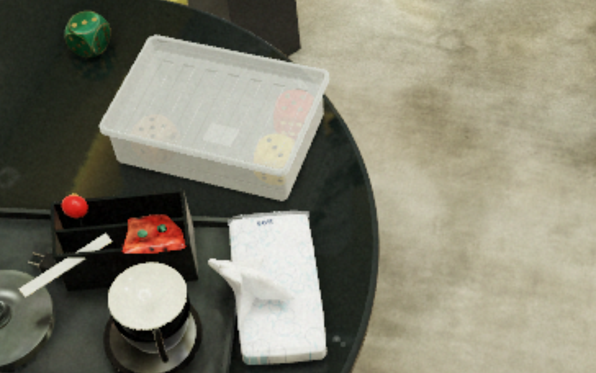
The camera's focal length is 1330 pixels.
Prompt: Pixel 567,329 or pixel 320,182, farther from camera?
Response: pixel 567,329

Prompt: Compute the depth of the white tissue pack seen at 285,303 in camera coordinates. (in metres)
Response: 1.59

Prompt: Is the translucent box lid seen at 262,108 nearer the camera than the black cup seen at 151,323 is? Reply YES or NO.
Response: NO

